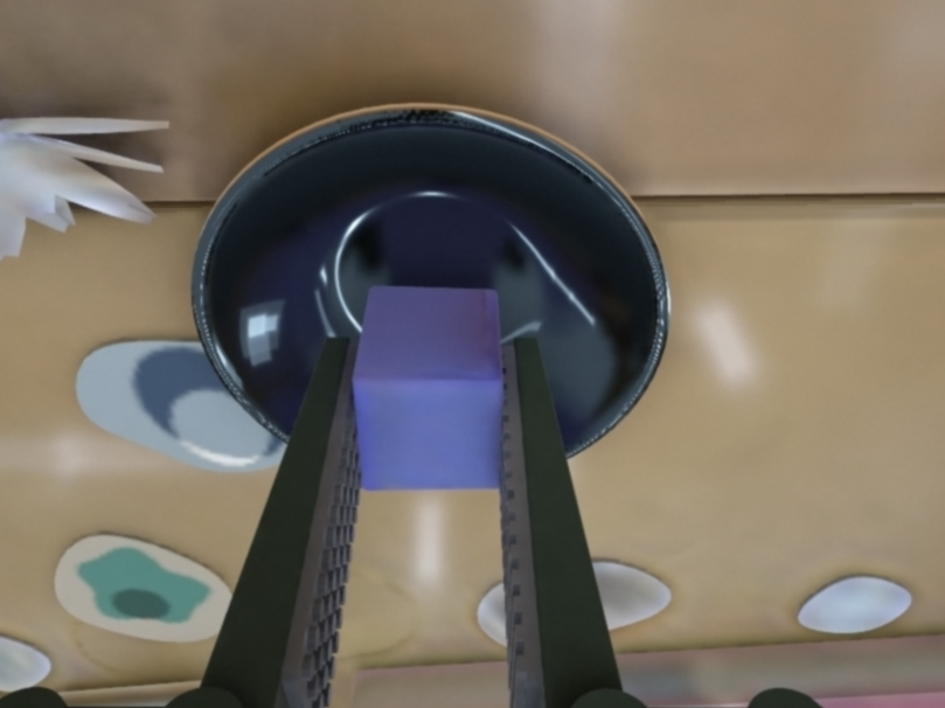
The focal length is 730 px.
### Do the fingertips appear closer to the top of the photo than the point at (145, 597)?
Yes.

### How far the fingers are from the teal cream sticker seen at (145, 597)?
6.7 in.

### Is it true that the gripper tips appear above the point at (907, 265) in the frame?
No.

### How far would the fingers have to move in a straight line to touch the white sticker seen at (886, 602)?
8.1 in.

